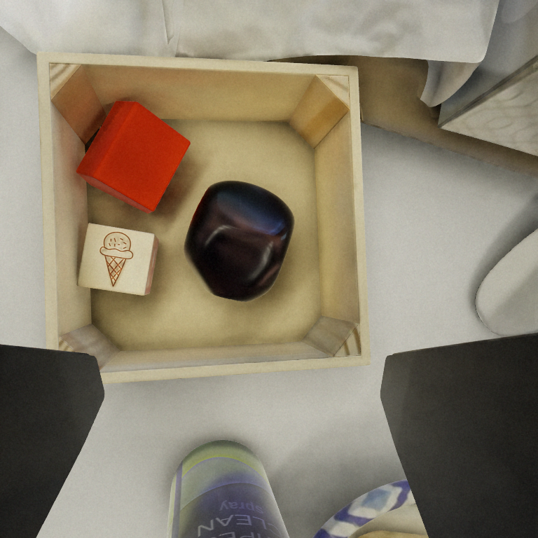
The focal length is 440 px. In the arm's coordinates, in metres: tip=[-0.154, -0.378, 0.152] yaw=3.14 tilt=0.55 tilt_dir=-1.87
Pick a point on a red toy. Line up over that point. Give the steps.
Red toy: pixel (127, 161)
Spot straight below the gripper: (211, 318)
Offset right in the picture ~ -0.039 m
Offset up in the picture ~ 0.075 m
Picture right, in the arm's axes = (cos(yaw), sin(yaw)) = (cos(3.14), sin(3.14)) = (-1.000, 0.002)
Picture up, in the arm's axes = (-sin(yaw), cos(yaw)) = (-0.002, -1.000)
Move = offset right * picture right + offset up * picture up = -0.039 * (-1.000, 0.002) + 0.075 * (-0.002, -1.000) = (0.039, -0.075) m
Goal = tip + move = (-0.154, -0.378) + (0.039, -0.075) = (-0.115, -0.453) m
Distance to move = sqrt(0.039**2 + (-0.075)**2) = 0.085 m
Already lined up (within 0.02 m)? 0.085 >= 0.02, so no
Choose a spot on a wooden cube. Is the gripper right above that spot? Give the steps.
Wooden cube: pixel (114, 261)
Spot straight below the gripper: (211, 318)
Offset right in the picture ~ -0.045 m
Offset up in the picture ~ 0.030 m
Picture right, in the arm's axes = (cos(yaw), sin(yaw)) = (cos(3.14), sin(3.14)) = (-1.000, 0.002)
Picture up, in the arm's axes = (-sin(yaw), cos(yaw)) = (-0.002, -1.000)
Move = offset right * picture right + offset up * picture up = -0.045 * (-1.000, 0.002) + 0.030 * (-0.002, -1.000) = (0.045, -0.030) m
Goal = tip + move = (-0.154, -0.378) + (0.045, -0.030) = (-0.109, -0.408) m
Distance to move = sqrt(0.045**2 + (-0.030)**2) = 0.054 m
Lined up (within 0.02 m)? 0.054 >= 0.02, so no
